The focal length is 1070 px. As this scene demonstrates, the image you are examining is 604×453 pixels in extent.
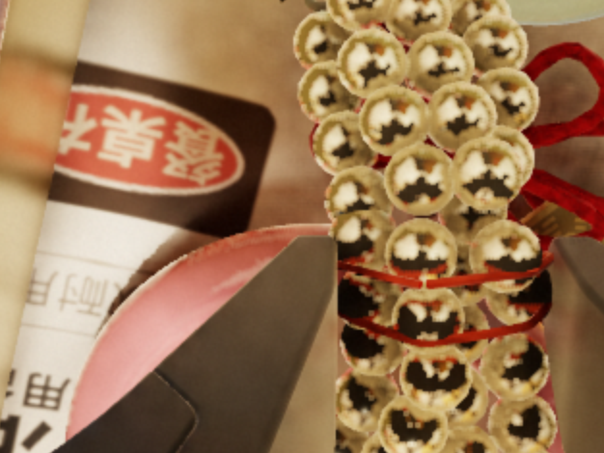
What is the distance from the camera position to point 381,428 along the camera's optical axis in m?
0.107

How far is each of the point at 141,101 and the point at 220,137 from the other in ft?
0.040

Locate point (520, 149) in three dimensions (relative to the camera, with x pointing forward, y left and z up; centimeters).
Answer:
(10.5, -2.2, 0.8)

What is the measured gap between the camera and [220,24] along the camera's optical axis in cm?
14.8

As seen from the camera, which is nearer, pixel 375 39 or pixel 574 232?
pixel 375 39

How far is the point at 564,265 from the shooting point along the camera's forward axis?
0.100 metres

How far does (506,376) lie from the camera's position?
0.355 feet

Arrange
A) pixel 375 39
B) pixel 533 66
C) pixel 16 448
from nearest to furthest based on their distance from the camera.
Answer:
pixel 375 39, pixel 533 66, pixel 16 448

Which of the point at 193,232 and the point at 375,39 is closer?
the point at 375,39

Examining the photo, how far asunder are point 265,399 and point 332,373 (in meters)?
0.025

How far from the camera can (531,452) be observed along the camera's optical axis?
0.110 meters

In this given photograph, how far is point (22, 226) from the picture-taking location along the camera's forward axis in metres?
0.141

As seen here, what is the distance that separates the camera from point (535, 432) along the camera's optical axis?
109mm

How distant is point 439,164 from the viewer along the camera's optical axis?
0.331 ft

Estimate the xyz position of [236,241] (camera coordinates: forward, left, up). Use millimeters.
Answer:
(145, 9, -2)

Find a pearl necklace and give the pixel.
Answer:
(496, 159)

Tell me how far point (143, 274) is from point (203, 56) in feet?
0.112

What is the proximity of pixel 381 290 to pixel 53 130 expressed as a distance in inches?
2.33
